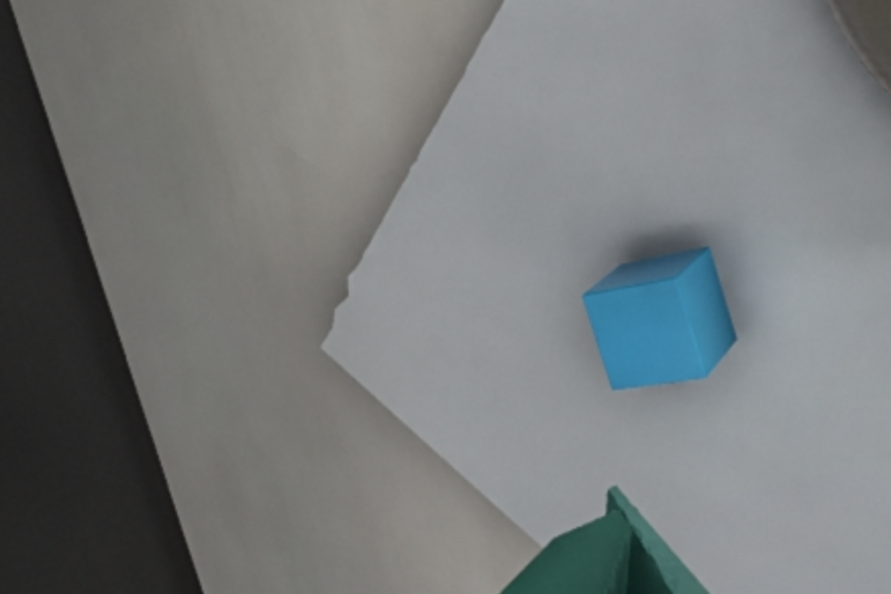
Q1. How far is the blue cube from where the picture was taken?
A1. Maybe 8.1 inches.

Q2. how wide would u say the blue cube is
A2. It's about 1.1 inches across.

